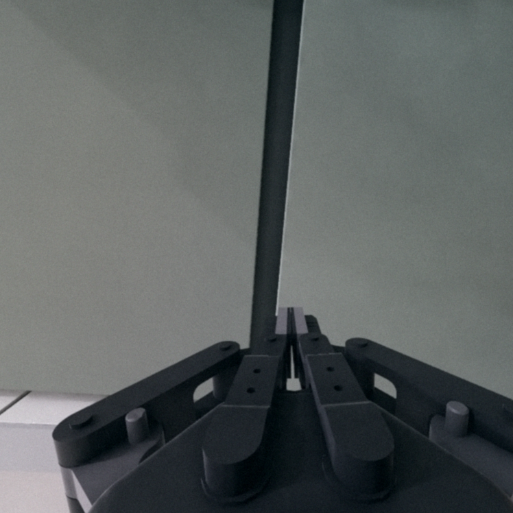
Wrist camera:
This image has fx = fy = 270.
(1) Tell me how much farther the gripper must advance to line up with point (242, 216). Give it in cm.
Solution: around 15.9 centimeters
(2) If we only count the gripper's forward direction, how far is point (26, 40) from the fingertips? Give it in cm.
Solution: around 15.0 centimeters
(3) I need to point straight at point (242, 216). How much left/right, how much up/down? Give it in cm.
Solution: left by 5.0 centimeters, then up by 5.7 centimeters
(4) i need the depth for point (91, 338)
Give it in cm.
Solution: around 31.8 centimeters
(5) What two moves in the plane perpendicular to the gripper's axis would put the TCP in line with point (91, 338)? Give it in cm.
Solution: left by 22.9 centimeters, then down by 8.3 centimeters
